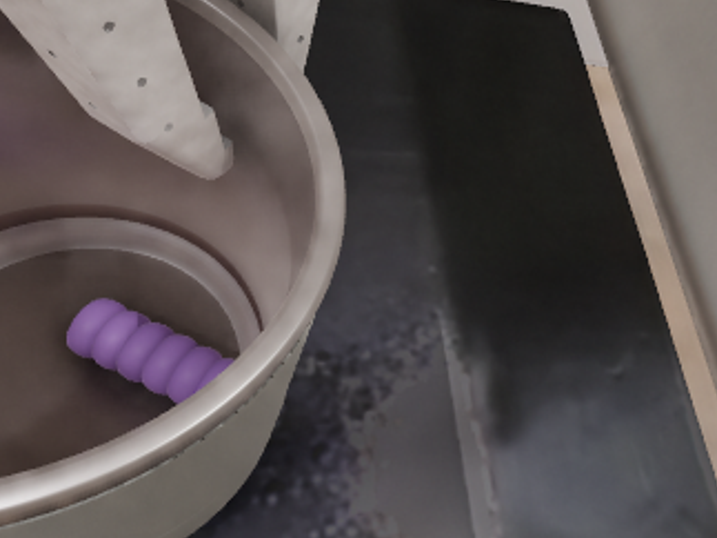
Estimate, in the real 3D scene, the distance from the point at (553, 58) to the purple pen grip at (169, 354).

I get 25.6 centimeters.

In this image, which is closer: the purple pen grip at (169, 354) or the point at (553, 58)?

Should be the purple pen grip at (169, 354).

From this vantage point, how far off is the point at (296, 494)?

19.7 centimeters.

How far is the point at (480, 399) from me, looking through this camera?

It's roughly 21.9 centimeters from the lens.

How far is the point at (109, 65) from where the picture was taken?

Roughly 8.8 centimeters from the viewpoint.

